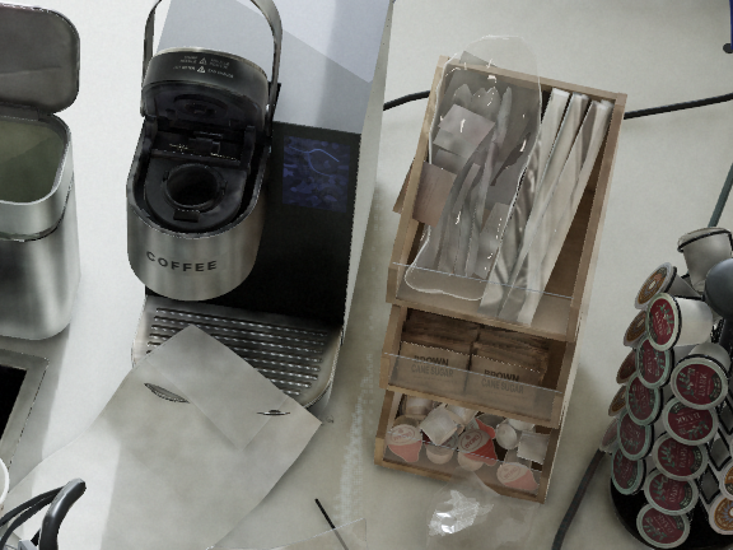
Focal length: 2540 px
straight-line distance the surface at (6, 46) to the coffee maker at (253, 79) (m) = 0.28
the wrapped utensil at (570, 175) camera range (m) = 2.21
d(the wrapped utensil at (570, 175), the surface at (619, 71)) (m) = 0.58
